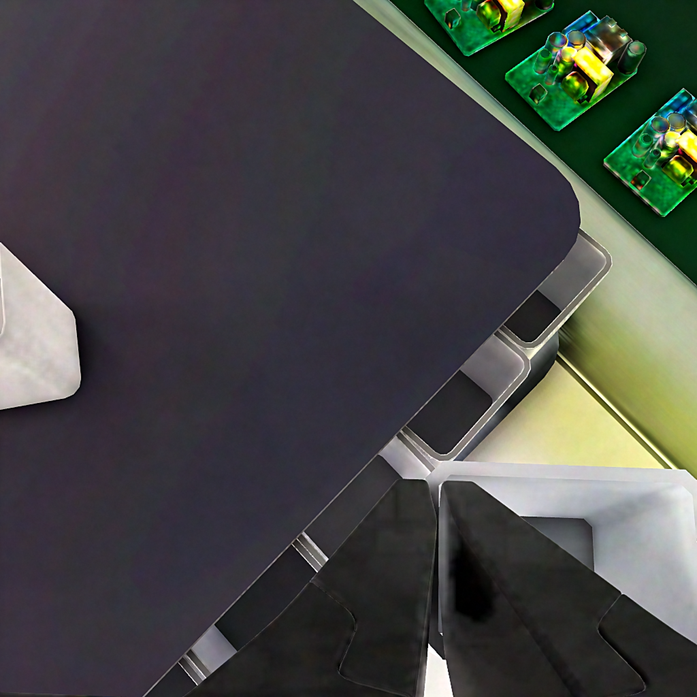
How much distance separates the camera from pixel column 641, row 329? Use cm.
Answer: Its depth is about 26.6cm.
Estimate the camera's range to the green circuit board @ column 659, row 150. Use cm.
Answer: Looks like 29.0cm.
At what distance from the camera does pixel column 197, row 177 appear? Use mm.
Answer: Estimated at 217mm.
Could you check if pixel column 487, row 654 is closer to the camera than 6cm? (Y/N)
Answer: N
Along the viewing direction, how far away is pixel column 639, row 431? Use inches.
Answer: Somewhere near 10.1in.
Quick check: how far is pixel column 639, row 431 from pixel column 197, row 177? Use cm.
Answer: 15.6cm or so.
